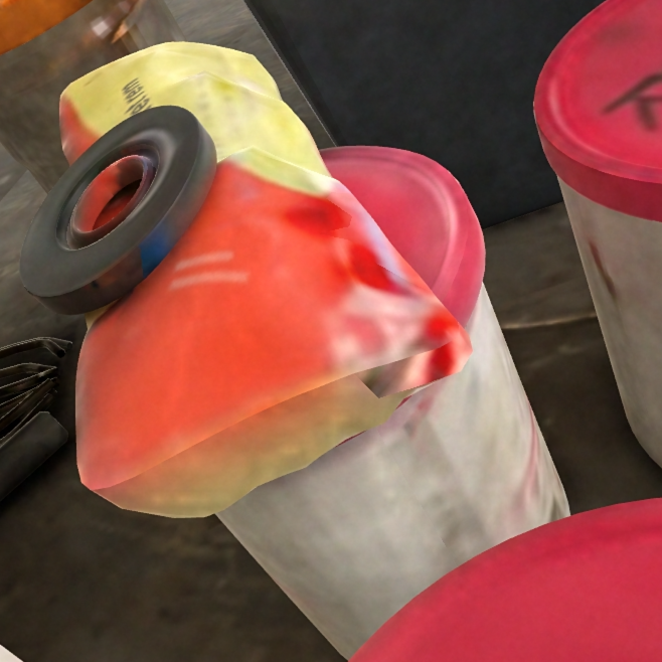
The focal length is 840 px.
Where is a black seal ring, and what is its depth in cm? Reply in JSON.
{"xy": [77, 263], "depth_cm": 17.2}
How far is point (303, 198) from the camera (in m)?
0.166
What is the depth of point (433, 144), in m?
0.331
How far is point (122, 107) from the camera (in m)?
0.236
